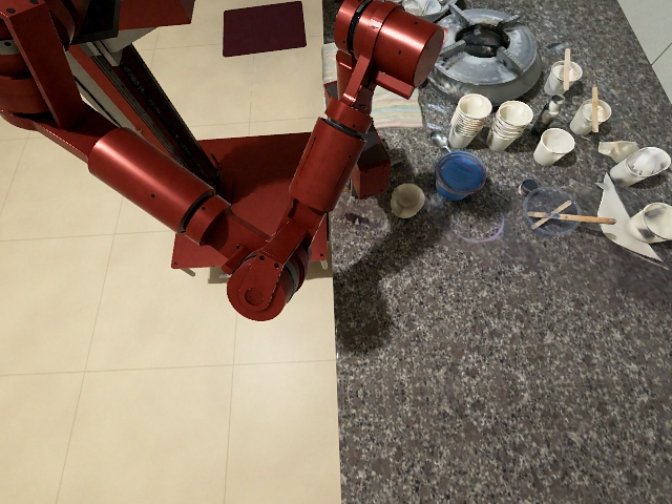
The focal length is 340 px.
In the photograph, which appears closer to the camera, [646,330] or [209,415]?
[646,330]

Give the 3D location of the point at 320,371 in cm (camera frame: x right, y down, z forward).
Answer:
(-5.8, 45.7, 128.7)

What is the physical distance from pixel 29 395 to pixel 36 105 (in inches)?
59.37

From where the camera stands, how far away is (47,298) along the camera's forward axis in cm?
145.6

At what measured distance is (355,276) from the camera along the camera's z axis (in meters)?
0.582

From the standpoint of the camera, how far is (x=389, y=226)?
613 mm

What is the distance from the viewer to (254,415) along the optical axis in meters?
1.244

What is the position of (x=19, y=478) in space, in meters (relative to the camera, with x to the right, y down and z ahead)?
(-1.144, 0.818, 1.213)

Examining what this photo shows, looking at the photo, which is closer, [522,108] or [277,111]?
[522,108]

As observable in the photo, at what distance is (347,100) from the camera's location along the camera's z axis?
0.340m

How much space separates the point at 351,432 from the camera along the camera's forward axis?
497 mm

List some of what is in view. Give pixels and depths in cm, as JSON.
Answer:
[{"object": "dark bottle", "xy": [544, 118], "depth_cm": 62.2}, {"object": "torn paper cup", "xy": [617, 233], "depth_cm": 58.2}]

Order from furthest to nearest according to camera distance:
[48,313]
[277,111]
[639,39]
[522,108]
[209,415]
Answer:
[277,111] → [48,313] → [209,415] → [639,39] → [522,108]

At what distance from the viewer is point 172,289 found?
4.724 feet

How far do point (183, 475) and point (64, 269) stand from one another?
40.57 inches

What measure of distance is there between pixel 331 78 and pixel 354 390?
2.106ft

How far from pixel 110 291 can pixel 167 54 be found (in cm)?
142.7

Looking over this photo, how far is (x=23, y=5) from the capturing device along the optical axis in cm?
25.5
